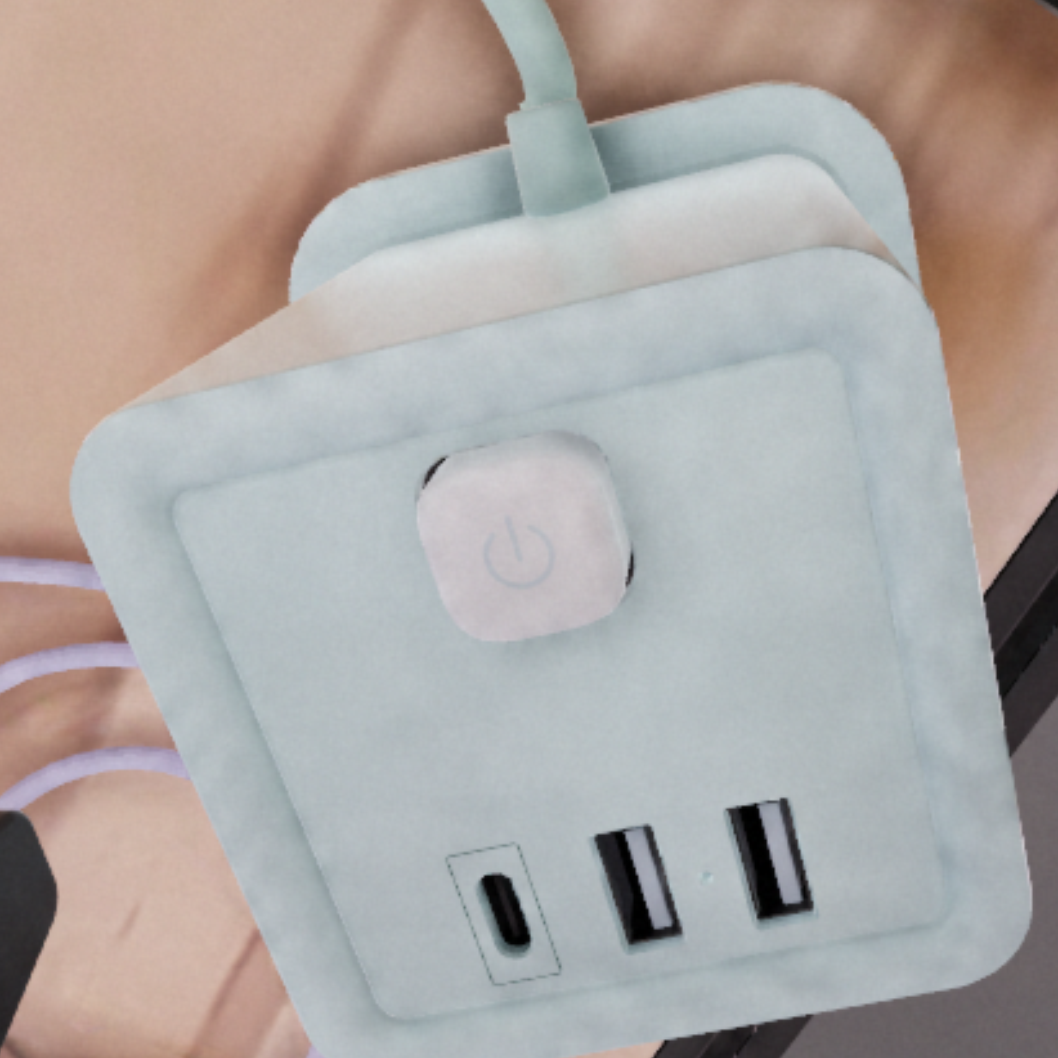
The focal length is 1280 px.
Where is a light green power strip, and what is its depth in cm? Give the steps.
Location: (521, 760)
Edges: (134, 656), (967, 506)
Size in pixels = sqrt((967 - 134)^2 + (656 - 506)^2) = 846 px
Actual size: about 6.5 cm
Distance = focal length * actual size / size in pixels = 1280 * 6.5 / 846 = 9.8 cm
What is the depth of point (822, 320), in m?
0.09
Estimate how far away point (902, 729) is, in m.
0.10
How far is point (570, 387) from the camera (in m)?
0.09
